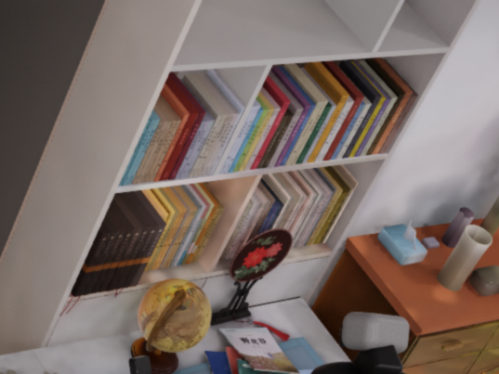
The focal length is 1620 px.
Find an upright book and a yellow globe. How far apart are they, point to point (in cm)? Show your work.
Upright book: pixel (299, 180), depth ≈ 472.2 cm
Yellow globe: pixel (169, 332), depth ≈ 435.9 cm
Gap across the image ≈ 55.5 cm
Depth gap = 472.2 − 435.9 = 36.3 cm
Distance = √(gap across the image² + depth gap²) = √(55.5² + 36.3²) = 66.3 cm
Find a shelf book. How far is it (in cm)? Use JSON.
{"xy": [308, 91], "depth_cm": 433.9}
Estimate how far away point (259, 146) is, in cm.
431.0
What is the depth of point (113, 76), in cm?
400.0
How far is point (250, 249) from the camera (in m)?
4.595
